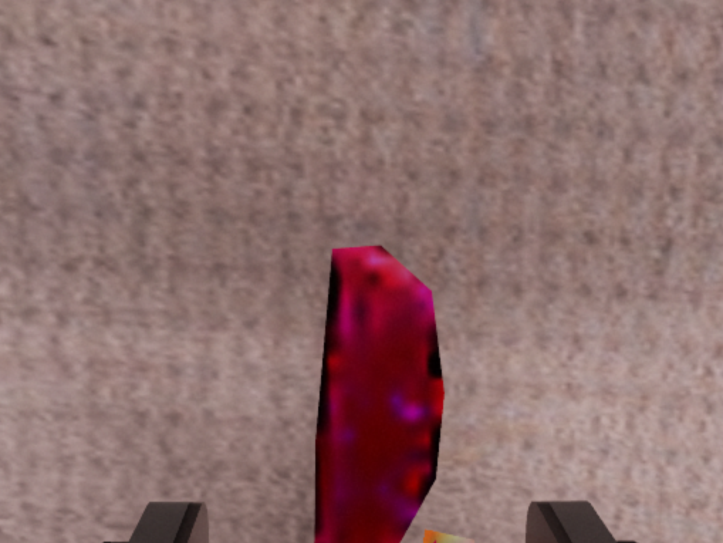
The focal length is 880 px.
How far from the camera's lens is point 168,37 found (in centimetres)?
17.3

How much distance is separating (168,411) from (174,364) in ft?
0.035

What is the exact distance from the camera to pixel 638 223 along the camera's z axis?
184 millimetres

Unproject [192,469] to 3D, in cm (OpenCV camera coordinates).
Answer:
(-3.7, 4.4, 19.0)

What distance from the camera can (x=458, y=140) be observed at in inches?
7.04

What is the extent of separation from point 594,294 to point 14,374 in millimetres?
124

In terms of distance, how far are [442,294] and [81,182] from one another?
78 mm

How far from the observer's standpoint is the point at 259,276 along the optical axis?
0.183 metres

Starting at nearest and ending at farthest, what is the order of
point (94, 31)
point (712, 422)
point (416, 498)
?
point (416, 498), point (94, 31), point (712, 422)

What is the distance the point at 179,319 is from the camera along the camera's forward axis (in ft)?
0.603

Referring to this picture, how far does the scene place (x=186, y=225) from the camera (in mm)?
180

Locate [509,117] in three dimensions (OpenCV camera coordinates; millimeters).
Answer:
(30, -31, 178)

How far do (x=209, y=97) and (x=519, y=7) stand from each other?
0.064m

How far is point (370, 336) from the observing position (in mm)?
108

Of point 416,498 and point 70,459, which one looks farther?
point 70,459

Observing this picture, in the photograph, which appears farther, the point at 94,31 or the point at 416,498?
the point at 94,31

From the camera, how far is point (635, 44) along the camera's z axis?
0.580 feet
